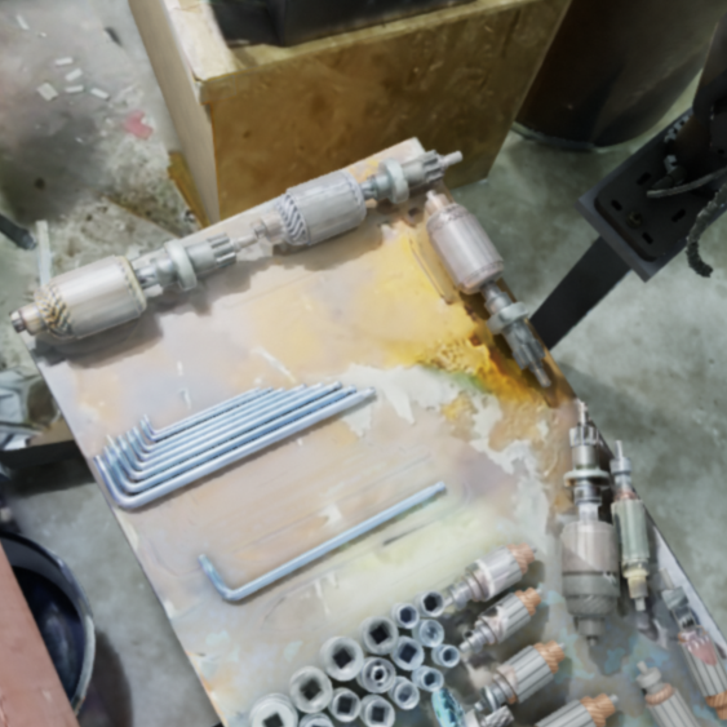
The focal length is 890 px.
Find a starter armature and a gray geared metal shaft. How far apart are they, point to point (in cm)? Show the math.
Starter armature: pixel (311, 208), depth ≈ 75.3 cm
Gray geared metal shaft: pixel (72, 293), depth ≈ 69.4 cm
Gap in the image plane ≈ 19.5 cm
Depth gap = 75.3 - 69.4 = 5.9 cm
Distance = √(gap in the image plane² + depth gap²) = √(19.5² + 5.9²) = 20.4 cm
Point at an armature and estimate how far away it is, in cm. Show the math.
Location: (588, 550)
Edges: (590, 421), (590, 645)
Apparent size = 645 - 421 = 224 px
True size ≈ 18.6 cm
Distance = focal length · true size / apparent size = 890 · 18.6 / 224 = 73.9 cm
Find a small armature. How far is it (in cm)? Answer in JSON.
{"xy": [501, 573], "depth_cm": 71.6}
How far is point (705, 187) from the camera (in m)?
0.696
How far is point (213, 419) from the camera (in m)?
0.735
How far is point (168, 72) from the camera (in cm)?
109.9
